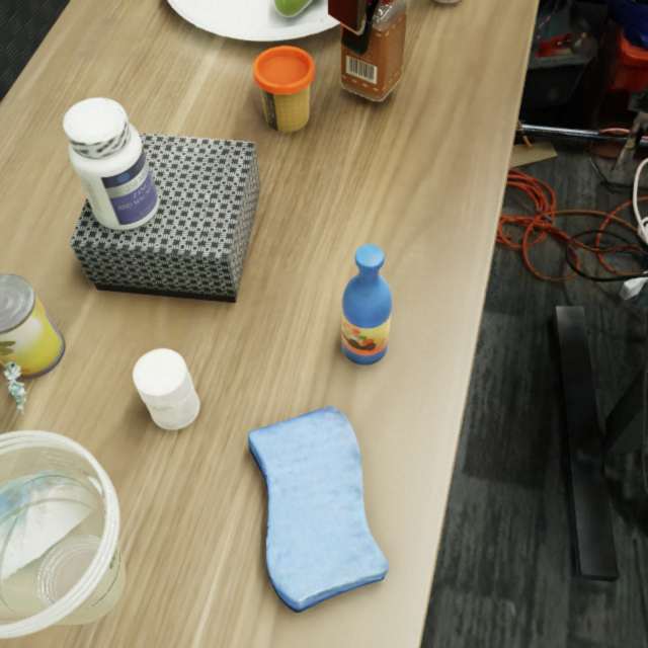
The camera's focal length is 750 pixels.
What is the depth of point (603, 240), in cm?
190.4
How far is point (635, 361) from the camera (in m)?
1.724
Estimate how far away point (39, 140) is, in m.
0.649
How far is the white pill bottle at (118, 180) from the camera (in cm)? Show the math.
Real size ≈ 4.5 cm
Endpoints: (84, 191), (150, 170)
Size in pixels = √((150 − 84)² + (191 − 170)²) = 69 px
Distance = focal length × real size ÷ size in pixels = 750 × 4.5 ÷ 69 = 48.9 cm
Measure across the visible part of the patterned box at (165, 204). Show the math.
Real size ≈ 11.8 cm
Endpoints: (158, 289), (172, 135)
Size in pixels = √((172 − 158)² + (289 − 135)²) = 155 px
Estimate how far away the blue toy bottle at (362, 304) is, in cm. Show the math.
Real size ≈ 3.2 cm
Endpoints: (342, 304), (391, 304)
Size in pixels = 391 − 342 = 49 px
Distance = focal length × real size ÷ size in pixels = 750 × 3.2 ÷ 49 = 49.0 cm
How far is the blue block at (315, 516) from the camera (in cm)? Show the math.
Real size ≈ 11.0 cm
Endpoints: (290, 418), (335, 595)
Size in pixels = √((335 − 290)² + (595 − 418)²) = 183 px
Distance = focal length × real size ÷ size in pixels = 750 × 11.0 ÷ 183 = 45.1 cm
